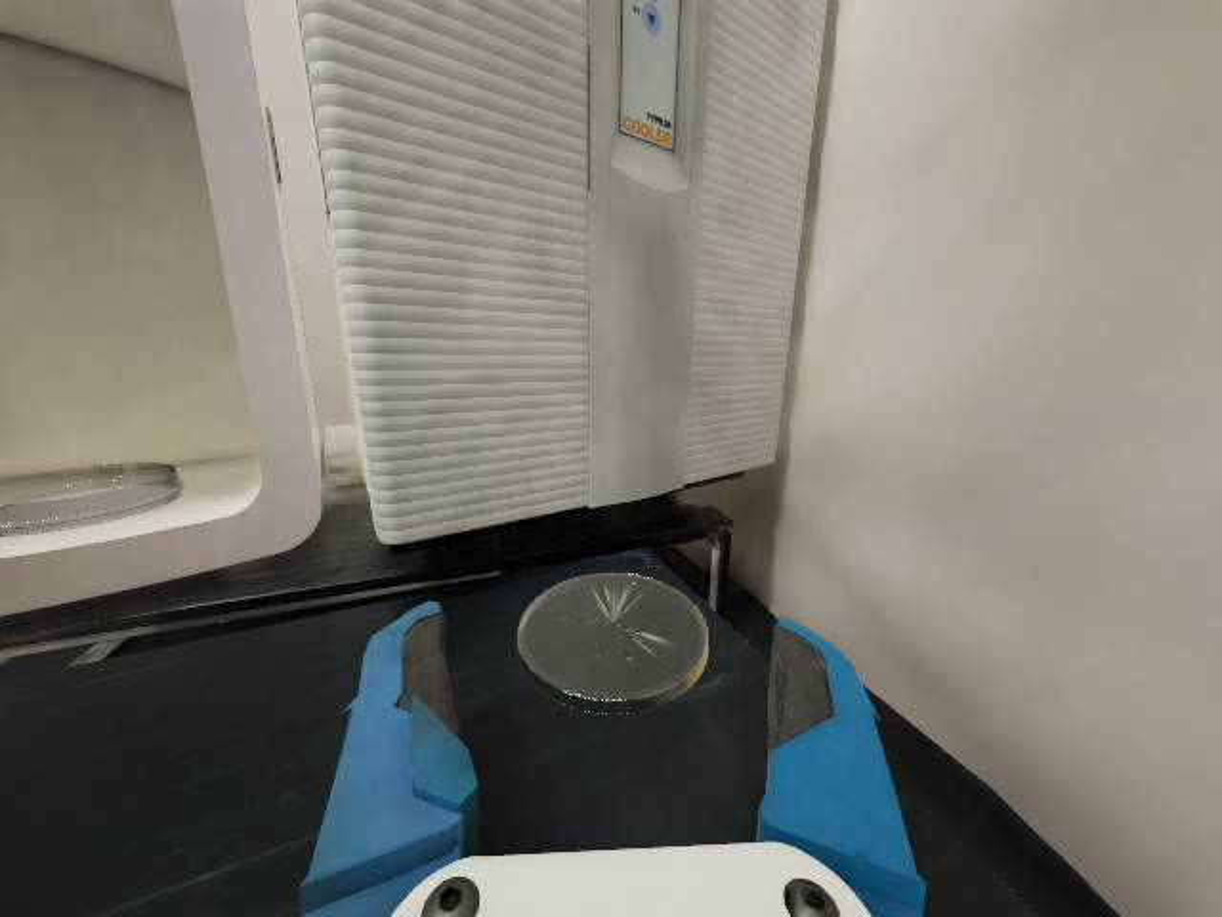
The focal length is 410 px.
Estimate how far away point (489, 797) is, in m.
0.14
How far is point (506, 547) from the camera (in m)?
0.31
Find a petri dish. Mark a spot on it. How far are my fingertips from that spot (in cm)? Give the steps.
Where the fingertips would meet: pixel (613, 631), depth ≈ 15.9 cm
Petri dish: pixel (634, 648), depth ≈ 19.4 cm
Ahead = object depth − fingertip depth = 19.4 − 15.9 = 3.5 cm
Right of the fingertips ≈ 1.0 cm
Down from the fingertips ≈ 2.4 cm
Distance = √(ahead² + right² + down²) = √(3.5² + 1.0² + 2.4²) = 4.4 cm
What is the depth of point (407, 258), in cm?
19.2
